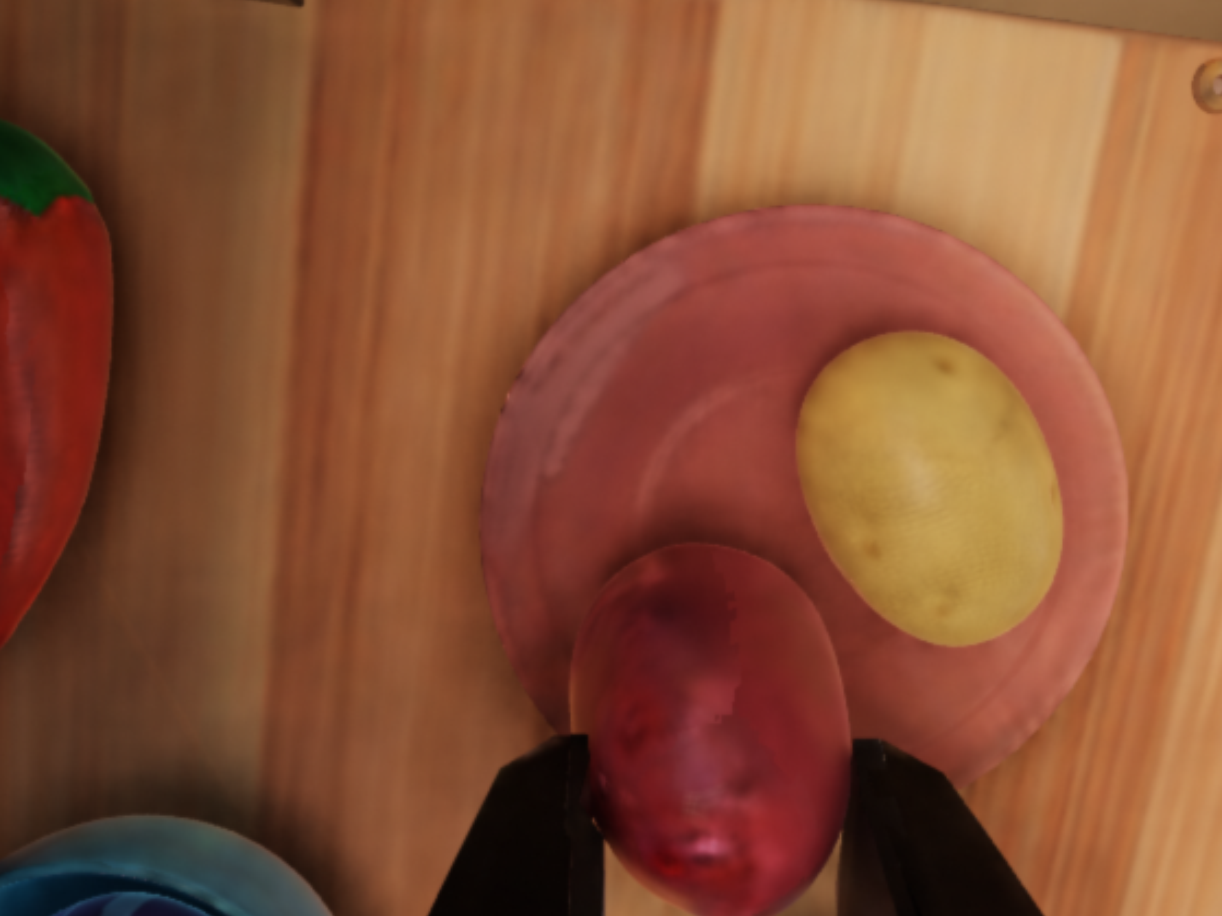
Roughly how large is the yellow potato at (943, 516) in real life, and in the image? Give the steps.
Actual size ≈ 4.4 cm
Endpoints: (872, 339), (991, 637)
Apparent size = √((991 - 872)² + (637 - 339)²) = 321 px
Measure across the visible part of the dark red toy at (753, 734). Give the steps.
Actual size ≈ 3.0 cm
Endpoints: (588, 734), (849, 734)
Apparent size = 849 - 588 = 261 px
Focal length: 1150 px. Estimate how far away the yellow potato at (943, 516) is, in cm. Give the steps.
Distance from the camera = focal length · actual size / apparent size = 1150 · 4.4 / 321 = 15.8 cm
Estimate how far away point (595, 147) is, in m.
0.173
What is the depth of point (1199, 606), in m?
0.187
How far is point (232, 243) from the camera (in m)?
0.177
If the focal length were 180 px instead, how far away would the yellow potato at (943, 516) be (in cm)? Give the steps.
Distance from the camera = focal length · actual size / apparent size = 180 · 4.4 / 321 = 2.5 cm
